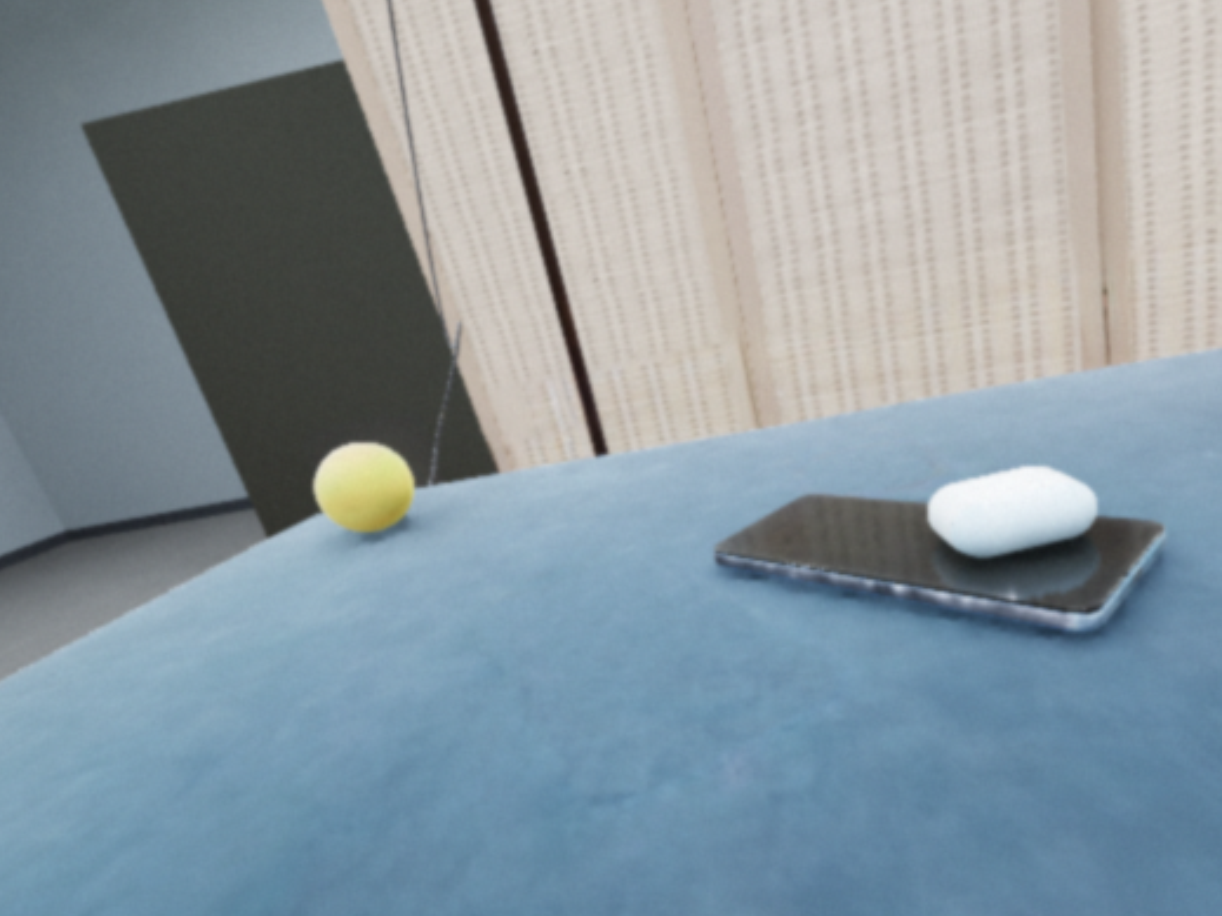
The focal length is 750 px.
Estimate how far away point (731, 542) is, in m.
0.33
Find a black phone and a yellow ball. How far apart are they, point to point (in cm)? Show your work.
Black phone: at (881, 530), depth ~ 30.9 cm
Yellow ball: at (359, 488), depth ~ 49.3 cm
Gap in the image plane ~ 30.8 cm
Depth gap = 49.3 - 30.9 = 18.4 cm
Straight-line distance = sqrt(gap in the image plane**2 + depth gap**2) = sqrt(30.8**2 + 18.4**2) = 35.9 cm
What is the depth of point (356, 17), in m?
1.08
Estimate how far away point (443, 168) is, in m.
1.14
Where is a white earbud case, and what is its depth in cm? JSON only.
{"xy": [964, 514], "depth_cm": 26.0}
